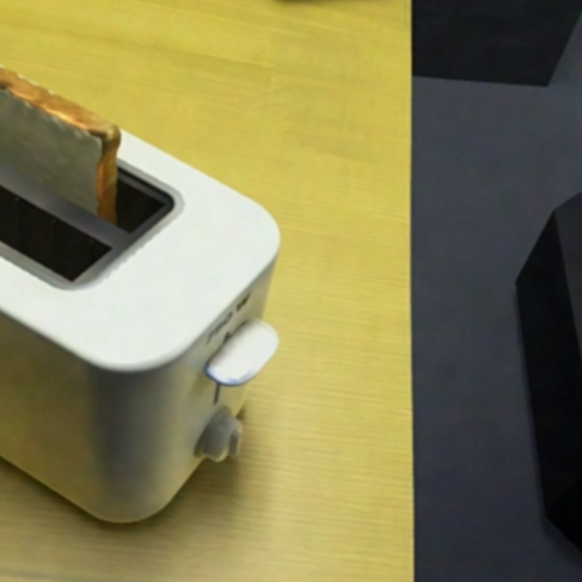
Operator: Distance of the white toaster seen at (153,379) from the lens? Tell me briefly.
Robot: About 39.5 centimeters from the camera.
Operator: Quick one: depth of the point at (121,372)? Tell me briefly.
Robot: 38.5 centimeters.
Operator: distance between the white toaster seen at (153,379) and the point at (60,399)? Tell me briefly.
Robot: About 5.5 centimeters, straight-line.
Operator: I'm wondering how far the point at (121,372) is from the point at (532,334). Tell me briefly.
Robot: roughly 121.3 centimeters
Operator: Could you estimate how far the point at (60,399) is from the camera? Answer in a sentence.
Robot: The depth is 42.3 centimeters.
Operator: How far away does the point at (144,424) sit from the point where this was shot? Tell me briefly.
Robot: Maybe 42.2 centimeters.
